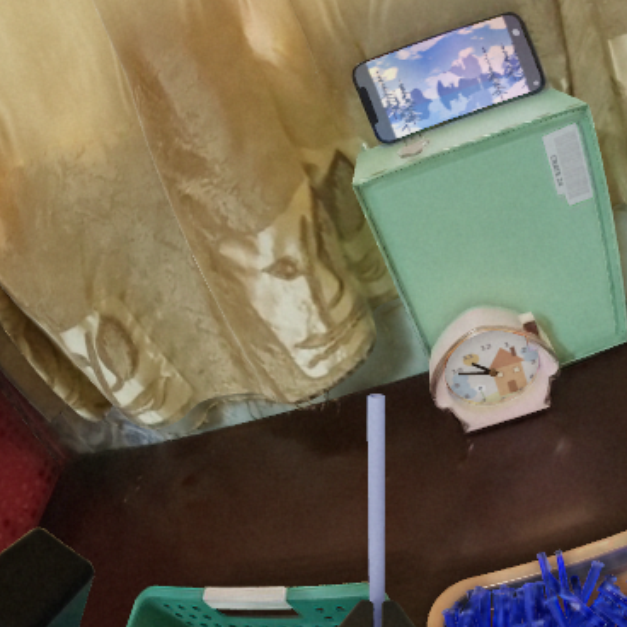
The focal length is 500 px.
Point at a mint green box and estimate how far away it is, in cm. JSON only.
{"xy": [544, 205], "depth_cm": 39.4}
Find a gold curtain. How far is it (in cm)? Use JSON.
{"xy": [167, 261], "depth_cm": 49.0}
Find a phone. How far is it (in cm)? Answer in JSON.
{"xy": [472, 79], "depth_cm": 41.3}
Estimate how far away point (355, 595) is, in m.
0.259
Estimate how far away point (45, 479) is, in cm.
58.6
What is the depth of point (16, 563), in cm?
8.6
